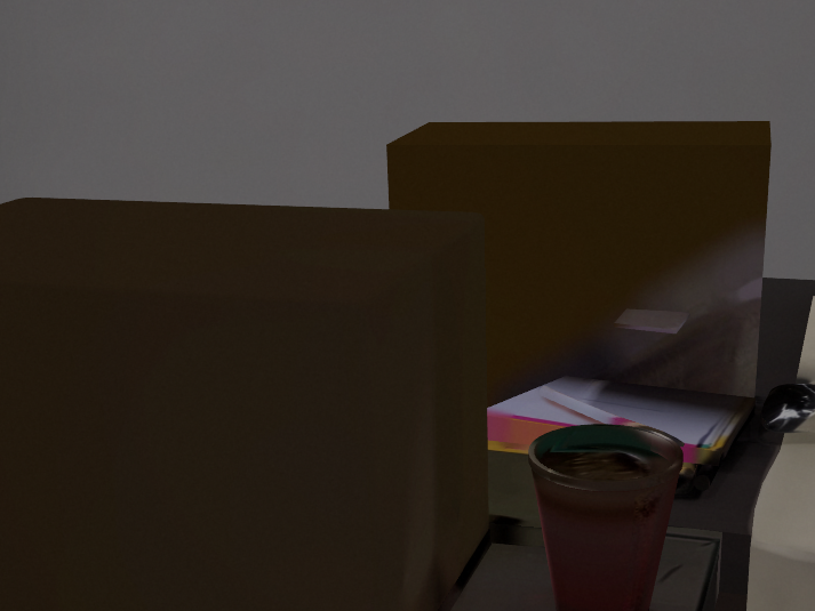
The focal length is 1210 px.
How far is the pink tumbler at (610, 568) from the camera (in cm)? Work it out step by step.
Physical span ~ 5.8 cm
Endpoints: (548, 567), (658, 569)
Apparent span = sqrt((658 - 548)**2 + (569 - 567)**2) = 110 px
Distance from the camera = focal length * physical span / apparent span = 1210 * 5.8 / 110 = 63.8 cm
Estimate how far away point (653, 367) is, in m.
0.92
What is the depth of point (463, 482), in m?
0.69
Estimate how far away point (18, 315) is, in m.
0.58
